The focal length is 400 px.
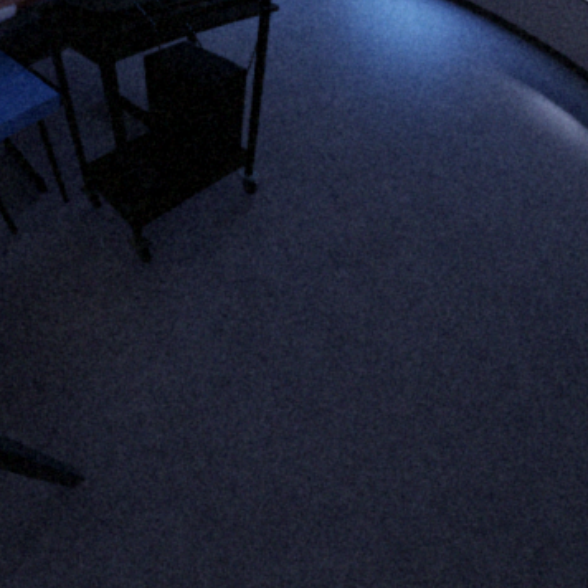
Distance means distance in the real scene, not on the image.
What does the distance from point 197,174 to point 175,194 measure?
0.102 meters

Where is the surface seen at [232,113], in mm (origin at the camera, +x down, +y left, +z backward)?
(-500, 158, -1032)

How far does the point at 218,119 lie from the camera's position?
1005 mm

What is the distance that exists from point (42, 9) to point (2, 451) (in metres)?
0.910

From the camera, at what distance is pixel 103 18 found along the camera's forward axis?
67.0 centimetres

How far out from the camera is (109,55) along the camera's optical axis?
58.1 cm

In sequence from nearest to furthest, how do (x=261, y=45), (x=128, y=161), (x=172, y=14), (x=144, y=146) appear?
(x=172, y=14), (x=128, y=161), (x=261, y=45), (x=144, y=146)

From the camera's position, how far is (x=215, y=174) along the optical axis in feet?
3.718

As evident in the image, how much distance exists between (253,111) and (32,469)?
1.047m

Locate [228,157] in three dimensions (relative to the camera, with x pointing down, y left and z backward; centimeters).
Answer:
(-41.5, 19.1, -117.0)

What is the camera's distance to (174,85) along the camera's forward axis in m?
0.933

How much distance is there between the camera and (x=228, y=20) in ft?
2.359

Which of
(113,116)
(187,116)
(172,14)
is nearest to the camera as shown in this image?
(172,14)

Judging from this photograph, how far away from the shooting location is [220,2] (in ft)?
2.250

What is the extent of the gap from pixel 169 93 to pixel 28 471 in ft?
3.204

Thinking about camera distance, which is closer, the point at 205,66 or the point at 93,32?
the point at 93,32

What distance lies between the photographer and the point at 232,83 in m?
0.943

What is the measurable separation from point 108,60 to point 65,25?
20.0cm

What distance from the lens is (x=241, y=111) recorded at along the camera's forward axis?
1063mm

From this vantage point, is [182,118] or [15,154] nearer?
[182,118]

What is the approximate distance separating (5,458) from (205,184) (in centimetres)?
90.1

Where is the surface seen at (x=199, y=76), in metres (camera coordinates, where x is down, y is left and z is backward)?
(-0.548, 0.222, -0.895)
